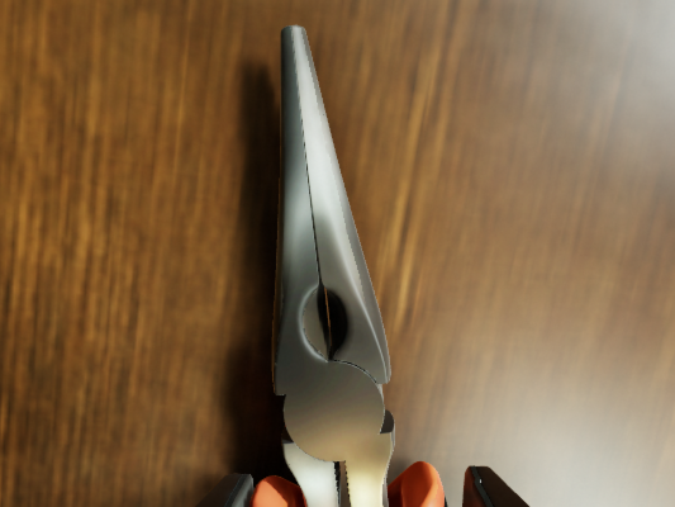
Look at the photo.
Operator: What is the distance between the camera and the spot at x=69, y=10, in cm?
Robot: about 8.7 cm
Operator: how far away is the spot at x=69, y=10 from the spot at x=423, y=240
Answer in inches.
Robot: about 2.8 in
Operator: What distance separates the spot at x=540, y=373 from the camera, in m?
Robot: about 0.104 m
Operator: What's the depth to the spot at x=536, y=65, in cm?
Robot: about 9.3 cm
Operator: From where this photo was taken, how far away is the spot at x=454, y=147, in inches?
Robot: about 3.7 in
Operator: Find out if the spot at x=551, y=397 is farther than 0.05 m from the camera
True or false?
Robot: true
